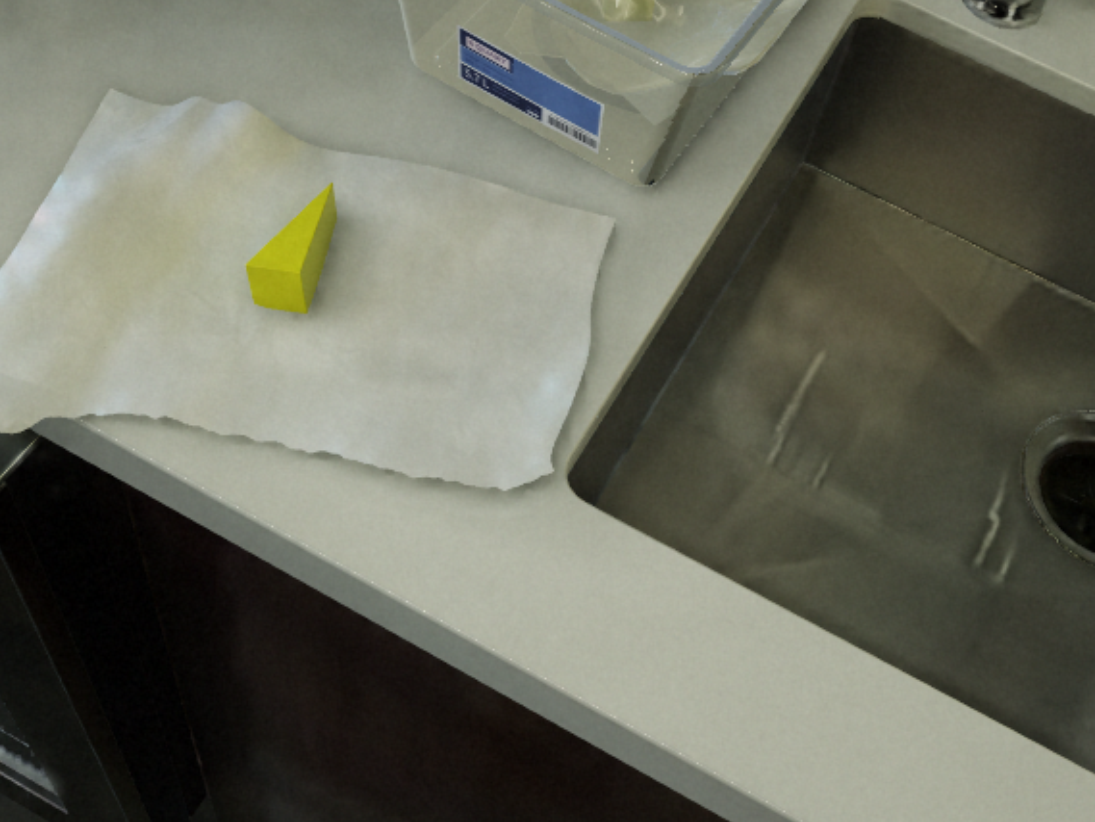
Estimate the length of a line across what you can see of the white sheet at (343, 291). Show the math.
True span ≈ 27.3 cm
Edges: (11, 254), (590, 320)
Span in the image = sqrt((590 - 11)^2 + (320 - 254)^2) = 583 px
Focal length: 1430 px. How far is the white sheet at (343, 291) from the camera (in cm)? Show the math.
Depth = focal length * true span / span in the image = 1430 * 27.3 / 583 = 67.0 cm
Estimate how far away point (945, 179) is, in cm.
96.5
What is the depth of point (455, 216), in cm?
72.0
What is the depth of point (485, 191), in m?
0.731
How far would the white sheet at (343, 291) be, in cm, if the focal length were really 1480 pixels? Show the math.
Depth = focal length * true span / span in the image = 1480 * 27.3 / 583 = 69.3 cm
